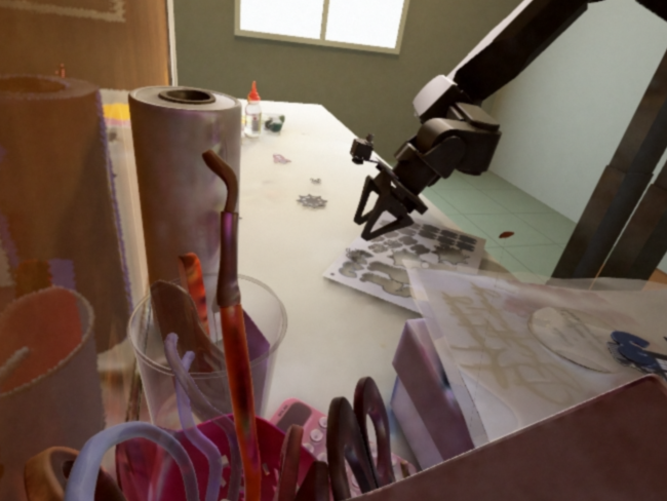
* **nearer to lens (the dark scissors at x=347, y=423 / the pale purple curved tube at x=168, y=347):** the dark scissors
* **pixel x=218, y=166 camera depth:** 227 mm
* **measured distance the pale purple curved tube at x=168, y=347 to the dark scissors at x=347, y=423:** 140 mm
